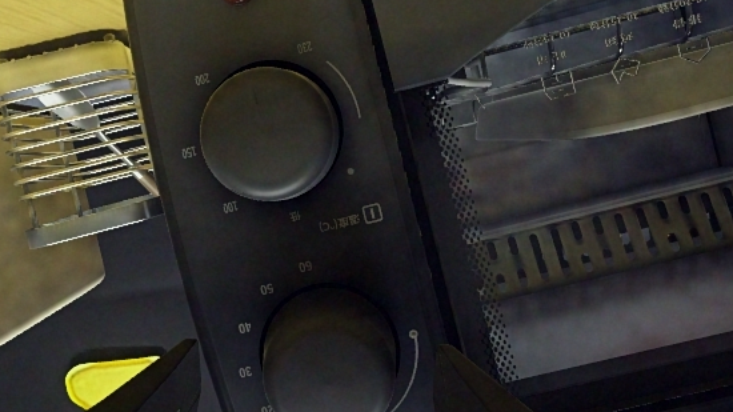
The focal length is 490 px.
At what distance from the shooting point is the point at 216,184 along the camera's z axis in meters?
0.13

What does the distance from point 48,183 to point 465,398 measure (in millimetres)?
397

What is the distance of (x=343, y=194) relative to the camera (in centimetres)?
13.7

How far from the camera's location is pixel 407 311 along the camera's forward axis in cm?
14.2

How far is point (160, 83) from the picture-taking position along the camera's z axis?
129 millimetres

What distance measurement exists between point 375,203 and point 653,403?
9.7 centimetres

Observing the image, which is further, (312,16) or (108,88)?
(108,88)

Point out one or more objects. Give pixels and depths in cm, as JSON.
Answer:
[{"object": "silver wire basket", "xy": [101, 63], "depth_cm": 23.9}]

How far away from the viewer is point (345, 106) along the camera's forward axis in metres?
0.13

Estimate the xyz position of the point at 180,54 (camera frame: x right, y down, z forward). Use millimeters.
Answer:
(-53, -43, 128)

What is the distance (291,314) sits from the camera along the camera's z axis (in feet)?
0.43

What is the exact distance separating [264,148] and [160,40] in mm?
47

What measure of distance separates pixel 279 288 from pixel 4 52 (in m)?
0.22

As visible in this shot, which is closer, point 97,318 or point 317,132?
point 317,132

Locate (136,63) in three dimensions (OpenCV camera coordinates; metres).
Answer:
(-0.066, -0.041, 0.129)

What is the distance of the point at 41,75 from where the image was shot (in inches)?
9.16

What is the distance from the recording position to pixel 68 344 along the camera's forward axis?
64.4 cm

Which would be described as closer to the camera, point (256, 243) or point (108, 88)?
point (256, 243)
